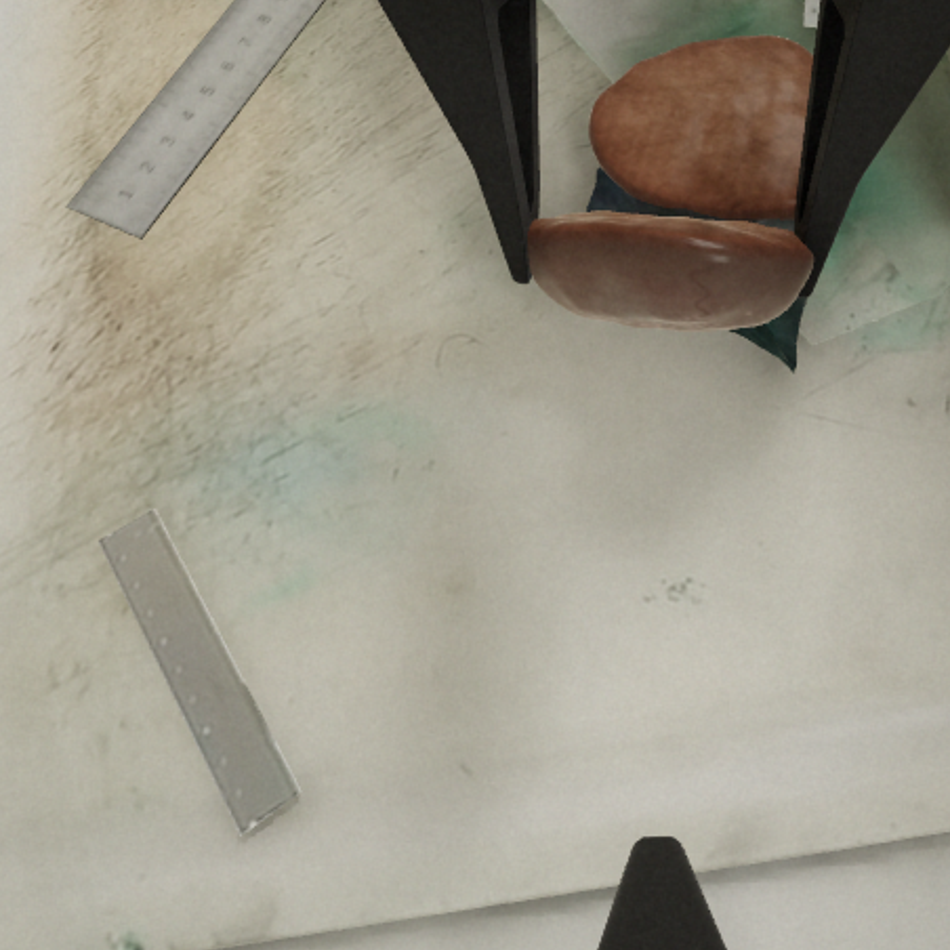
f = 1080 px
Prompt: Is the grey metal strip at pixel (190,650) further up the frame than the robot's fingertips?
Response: Yes

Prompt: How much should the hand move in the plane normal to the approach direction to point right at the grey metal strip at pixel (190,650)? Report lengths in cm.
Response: 10.3 centimeters to the left; 5.9 centimeters down

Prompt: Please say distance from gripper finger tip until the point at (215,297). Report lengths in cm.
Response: Approximately 21.6 centimeters

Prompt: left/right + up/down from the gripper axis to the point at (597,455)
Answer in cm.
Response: 1.2 centimeters to the left; 2.9 centimeters down

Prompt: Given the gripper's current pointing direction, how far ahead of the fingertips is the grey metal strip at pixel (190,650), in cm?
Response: Approximately 11.2 centimeters

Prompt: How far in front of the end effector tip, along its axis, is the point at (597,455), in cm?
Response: Approximately 14.9 centimeters

